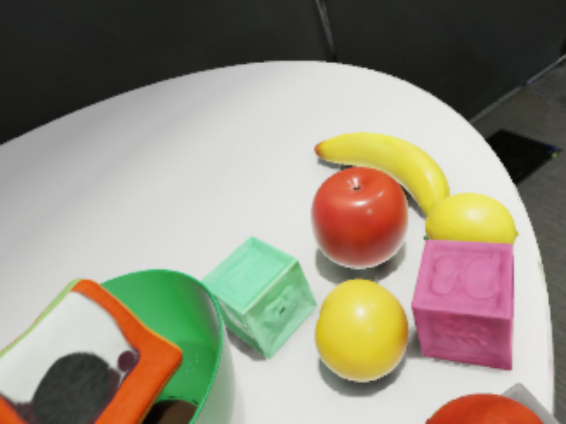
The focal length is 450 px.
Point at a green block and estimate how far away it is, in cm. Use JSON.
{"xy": [269, 296], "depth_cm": 30.6}
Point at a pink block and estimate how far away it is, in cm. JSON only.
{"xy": [450, 275], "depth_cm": 26.9}
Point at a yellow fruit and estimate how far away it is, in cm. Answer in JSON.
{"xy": [351, 325], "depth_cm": 26.1}
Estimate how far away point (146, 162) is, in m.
0.620
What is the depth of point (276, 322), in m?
0.314
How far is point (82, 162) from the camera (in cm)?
68.2
